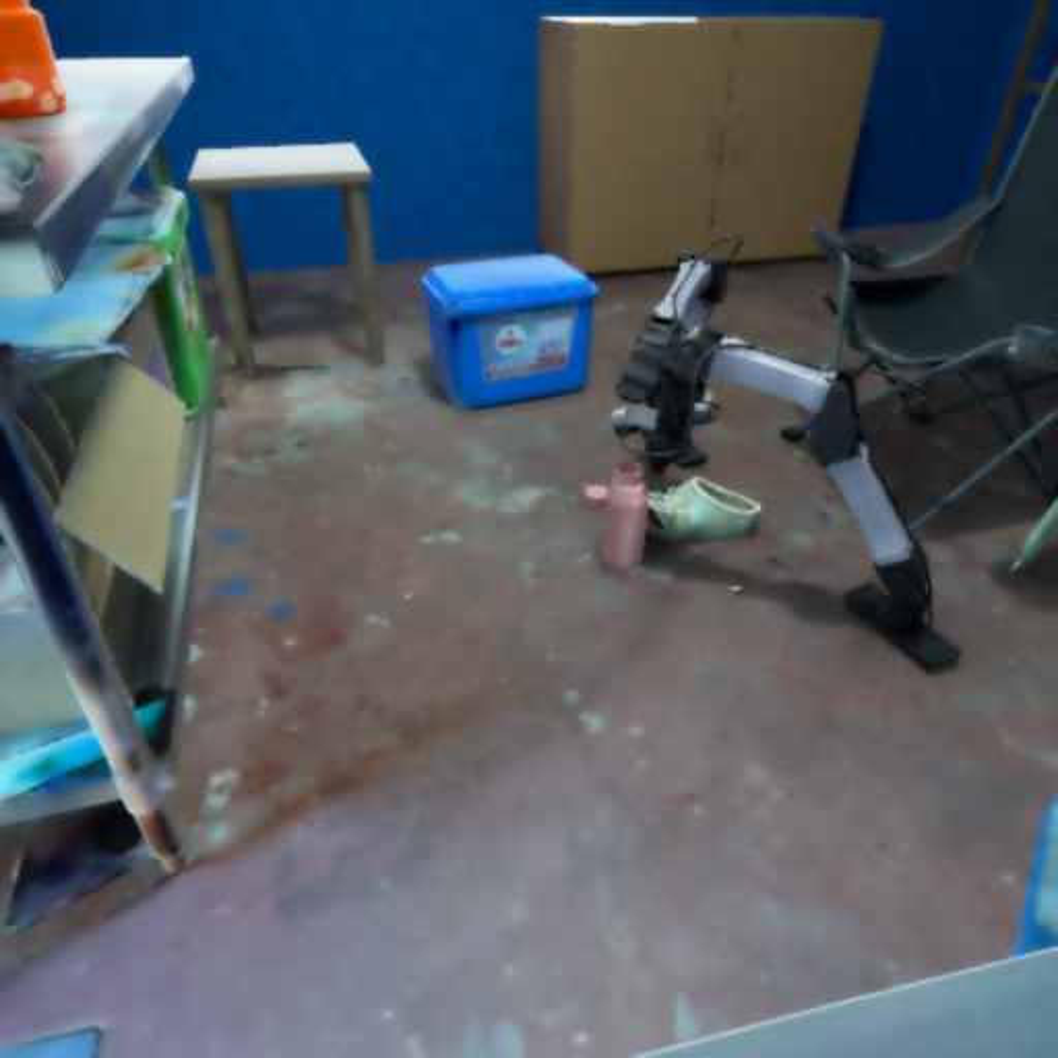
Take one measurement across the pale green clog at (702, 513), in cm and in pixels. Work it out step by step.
Actual size ≈ 12.3 cm
Edges: (699, 477), (704, 537)
Size in pixels = √((704 - 699)² + (537 - 477)²) = 60 px
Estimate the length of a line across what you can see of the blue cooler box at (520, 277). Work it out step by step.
Actual size ≈ 37.9 cm
Edges: (434, 288), (580, 271)
Size in pixels = √((580 - 434)² + (288 - 271)²) = 147 px
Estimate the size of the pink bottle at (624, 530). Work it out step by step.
Actual size ≈ 20.5 cm
Edges: (621, 570), (630, 462)
Size in pixels = √((630 - 621)² + (570 - 462)²) = 108 px
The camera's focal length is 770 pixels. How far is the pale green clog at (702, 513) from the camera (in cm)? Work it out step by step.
Depth = focal length · actual size / size in pixels = 770 · 12.3 / 60 = 157.8 cm
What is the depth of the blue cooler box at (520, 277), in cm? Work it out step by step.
Depth = focal length · actual size / size in pixels = 770 · 37.9 / 147 = 198.5 cm
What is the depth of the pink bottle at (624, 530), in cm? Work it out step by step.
Depth = focal length · actual size / size in pixels = 770 · 20.5 / 108 = 146.2 cm
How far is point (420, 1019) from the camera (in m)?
0.83
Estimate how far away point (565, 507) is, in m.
1.65
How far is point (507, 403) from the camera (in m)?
2.02
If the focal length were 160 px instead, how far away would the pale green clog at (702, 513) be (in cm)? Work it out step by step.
Depth = focal length · actual size / size in pixels = 160 · 12.3 / 60 = 32.8 cm
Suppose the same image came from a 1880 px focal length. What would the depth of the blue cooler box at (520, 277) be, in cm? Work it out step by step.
Depth = focal length · actual size / size in pixels = 1880 · 37.9 / 147 = 484.7 cm
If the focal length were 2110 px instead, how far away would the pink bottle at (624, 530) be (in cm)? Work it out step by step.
Depth = focal length · actual size / size in pixels = 2110 · 20.5 / 108 = 400.5 cm
